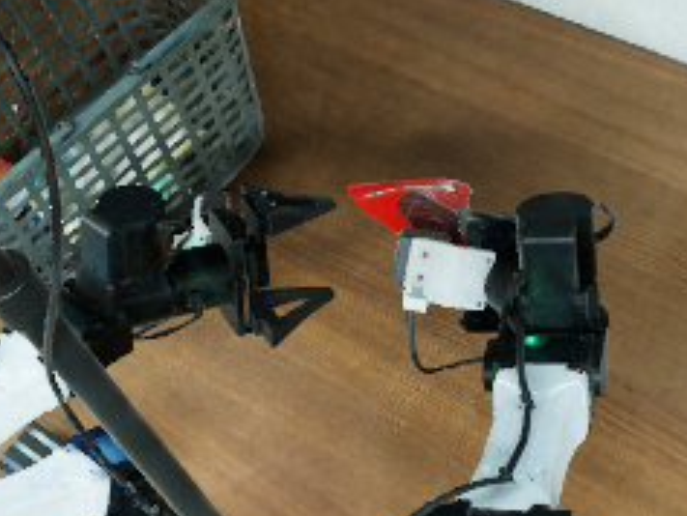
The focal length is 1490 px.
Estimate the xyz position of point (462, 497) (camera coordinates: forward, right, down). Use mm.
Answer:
(925, 74, 149)

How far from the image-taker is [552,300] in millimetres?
1113

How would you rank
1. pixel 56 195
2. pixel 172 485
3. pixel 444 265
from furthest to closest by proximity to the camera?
pixel 444 265
pixel 172 485
pixel 56 195

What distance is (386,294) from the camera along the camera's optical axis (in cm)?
158.5

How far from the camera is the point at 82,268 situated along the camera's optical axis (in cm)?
123.5

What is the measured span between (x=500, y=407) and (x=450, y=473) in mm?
439

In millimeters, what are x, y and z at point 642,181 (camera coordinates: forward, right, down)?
(1592, 313, -80)

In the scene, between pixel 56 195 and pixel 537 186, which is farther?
pixel 537 186

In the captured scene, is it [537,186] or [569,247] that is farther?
[537,186]

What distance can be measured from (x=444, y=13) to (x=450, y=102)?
14.0 cm

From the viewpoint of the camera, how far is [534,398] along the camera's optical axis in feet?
3.348

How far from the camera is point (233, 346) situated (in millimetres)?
1593

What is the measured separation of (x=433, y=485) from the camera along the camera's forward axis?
56.92 inches

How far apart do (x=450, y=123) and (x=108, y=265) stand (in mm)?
603

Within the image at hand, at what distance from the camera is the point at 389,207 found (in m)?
1.334

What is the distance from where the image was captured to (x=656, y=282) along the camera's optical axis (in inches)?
59.75

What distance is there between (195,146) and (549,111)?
1.292 feet

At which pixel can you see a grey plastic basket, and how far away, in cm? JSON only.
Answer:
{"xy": [221, 143], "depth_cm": 172.5}
